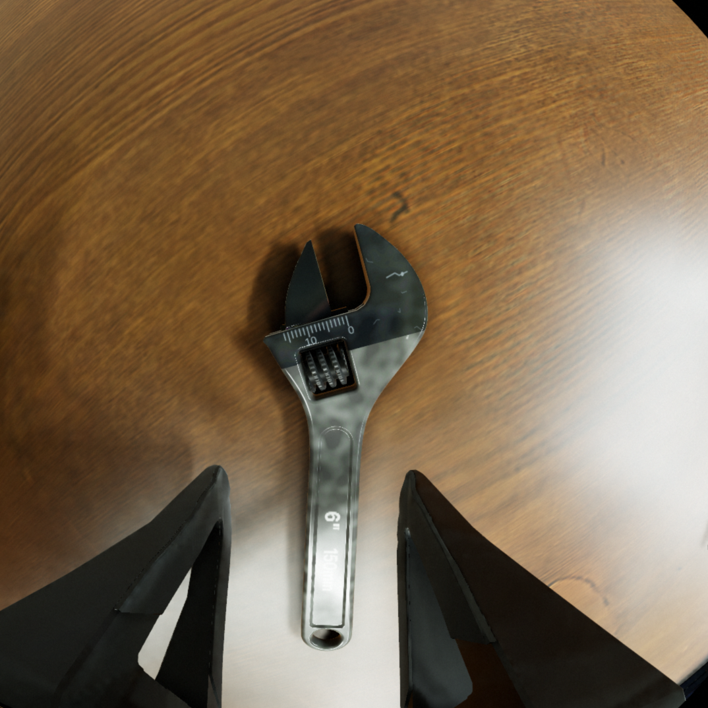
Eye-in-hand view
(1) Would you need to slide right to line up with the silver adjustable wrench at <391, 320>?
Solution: yes
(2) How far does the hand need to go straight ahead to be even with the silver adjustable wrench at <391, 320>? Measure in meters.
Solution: 0.018 meters
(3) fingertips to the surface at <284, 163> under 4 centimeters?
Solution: no
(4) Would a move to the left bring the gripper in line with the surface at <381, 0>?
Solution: no
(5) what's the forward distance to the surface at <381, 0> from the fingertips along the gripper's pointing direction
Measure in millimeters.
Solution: 62 millimeters
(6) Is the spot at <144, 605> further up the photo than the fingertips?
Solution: no
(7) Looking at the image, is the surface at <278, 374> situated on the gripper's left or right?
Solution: left
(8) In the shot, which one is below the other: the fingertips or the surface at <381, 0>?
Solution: the fingertips
